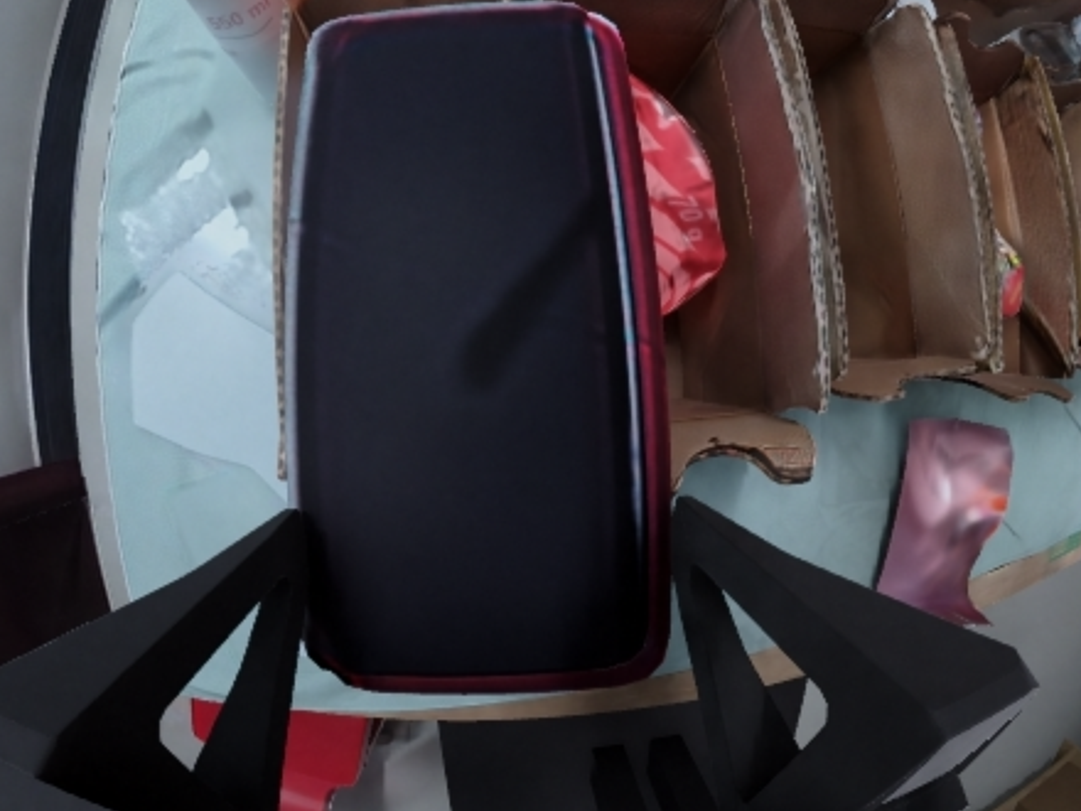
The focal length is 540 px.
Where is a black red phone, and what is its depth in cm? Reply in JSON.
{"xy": [409, 387], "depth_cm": 11.2}
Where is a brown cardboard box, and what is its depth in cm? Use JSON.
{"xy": [905, 286], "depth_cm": 25.7}
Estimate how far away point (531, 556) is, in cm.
10.8
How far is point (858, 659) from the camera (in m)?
0.05
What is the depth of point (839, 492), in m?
0.40
